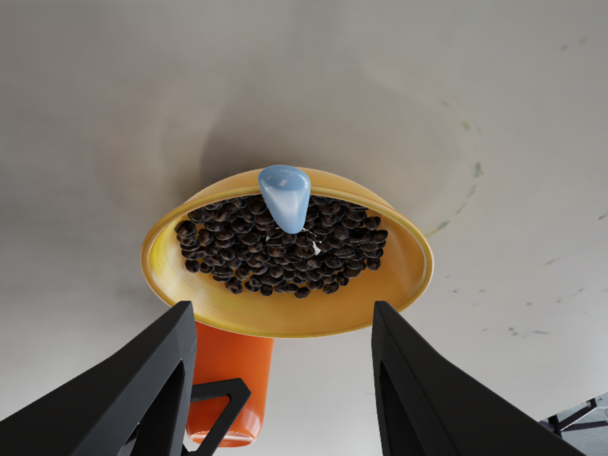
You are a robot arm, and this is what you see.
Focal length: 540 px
**Teleop here — fingers closer to the spoon at (x=280, y=201) or pixel (x=591, y=283)?
(A) pixel (x=591, y=283) (B) the spoon at (x=280, y=201)**
B

**Teleop here — fingers closer to pixel (x=209, y=155) or pixel (x=531, y=141)?
(A) pixel (x=531, y=141) (B) pixel (x=209, y=155)**
B

